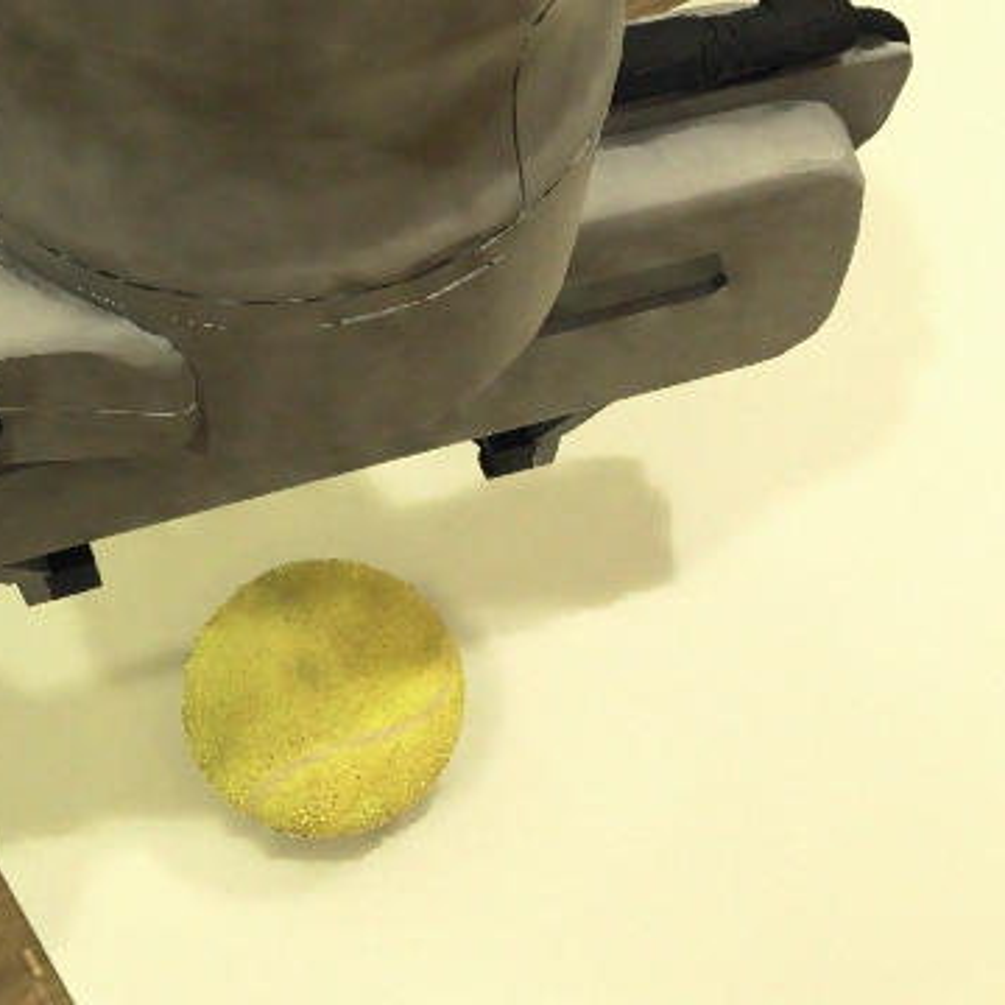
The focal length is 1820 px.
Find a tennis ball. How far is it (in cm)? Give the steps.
Location: (283, 696)
Opposite edges: (184, 697), (465, 697)
Size in pixels = 465 − 184 = 281 px
True size ≈ 6.2 cm
Distance = focal length × true size / size in pixels = 1820 × 6.2 / 281 = 40.2 cm
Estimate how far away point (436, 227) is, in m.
0.202
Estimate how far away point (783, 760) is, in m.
0.470
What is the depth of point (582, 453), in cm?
49.2
